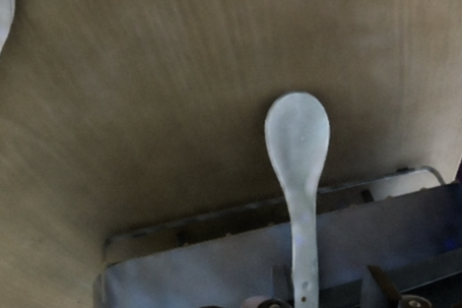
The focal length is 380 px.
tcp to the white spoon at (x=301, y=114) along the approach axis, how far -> The white spoon at (x=301, y=114): 9.8 cm.
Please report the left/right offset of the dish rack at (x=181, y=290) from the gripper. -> Probably 7.7 cm left.
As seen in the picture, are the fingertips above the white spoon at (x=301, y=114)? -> No.
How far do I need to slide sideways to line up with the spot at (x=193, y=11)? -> Something like 6.3 cm left.
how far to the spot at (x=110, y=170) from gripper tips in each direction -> Should be 13.4 cm left, 3.8 cm up and 9.8 cm forward.
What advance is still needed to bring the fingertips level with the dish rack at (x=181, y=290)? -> I'd say 5.4 cm.
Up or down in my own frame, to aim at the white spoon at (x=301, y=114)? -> Up, in its own frame.
